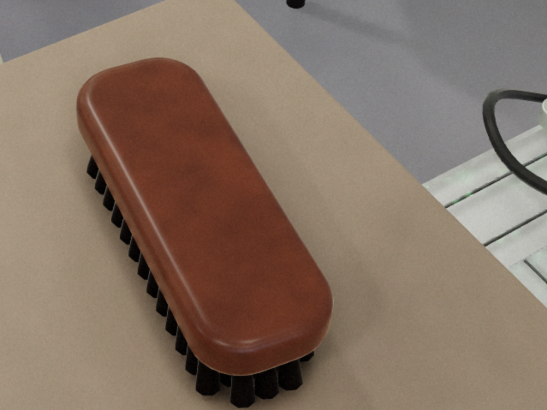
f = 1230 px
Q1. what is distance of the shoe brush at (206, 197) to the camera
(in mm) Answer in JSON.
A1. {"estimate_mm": 423}

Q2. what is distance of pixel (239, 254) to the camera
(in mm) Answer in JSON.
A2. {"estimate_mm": 407}

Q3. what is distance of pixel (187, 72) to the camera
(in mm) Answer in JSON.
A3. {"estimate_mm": 463}

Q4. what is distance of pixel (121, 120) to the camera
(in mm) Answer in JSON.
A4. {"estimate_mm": 444}

